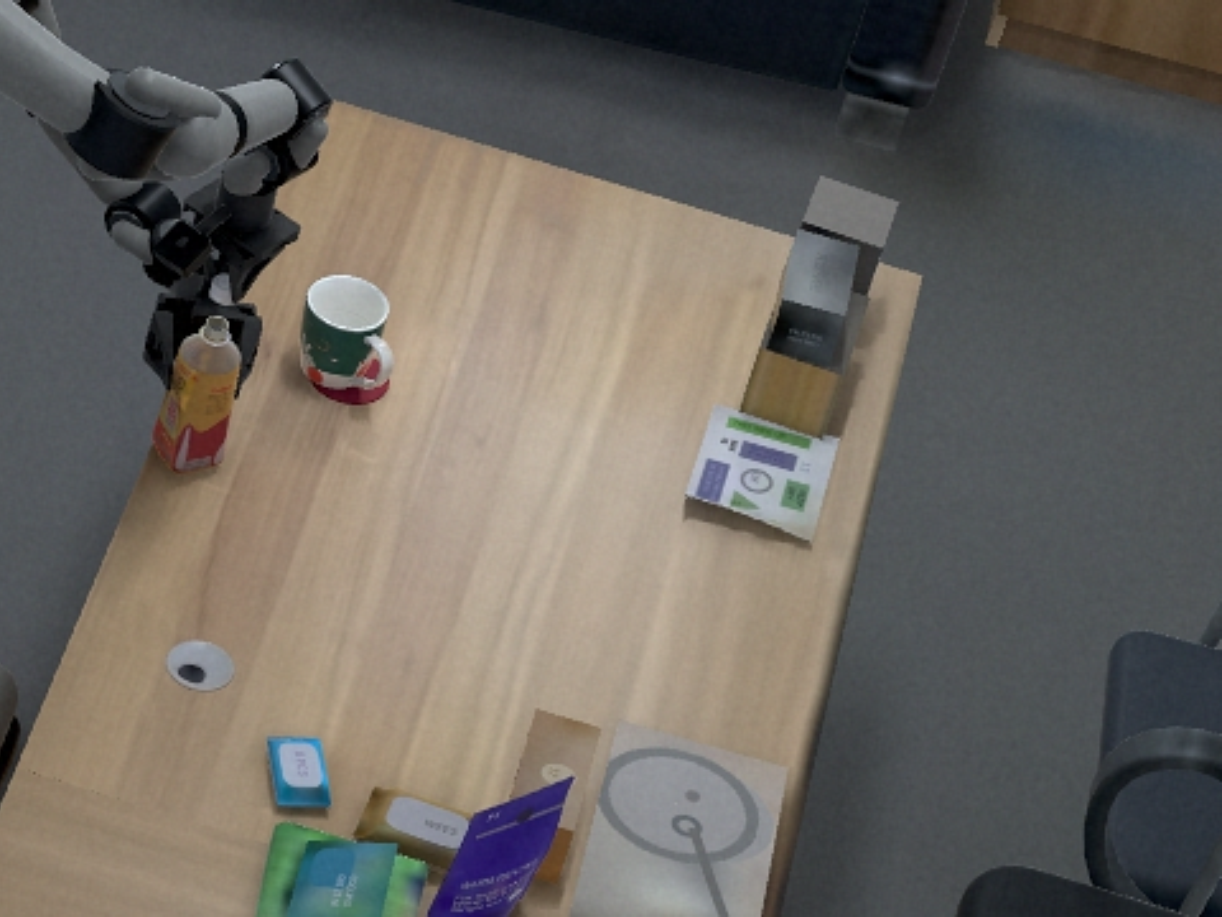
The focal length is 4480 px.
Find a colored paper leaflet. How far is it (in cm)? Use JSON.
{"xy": [780, 457], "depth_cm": 475.5}
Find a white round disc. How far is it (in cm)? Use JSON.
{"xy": [182, 663], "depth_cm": 435.7}
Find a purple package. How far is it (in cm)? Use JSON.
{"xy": [479, 880], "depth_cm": 411.8}
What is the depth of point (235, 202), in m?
4.317
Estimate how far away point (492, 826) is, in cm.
406.2
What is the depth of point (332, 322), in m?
4.723
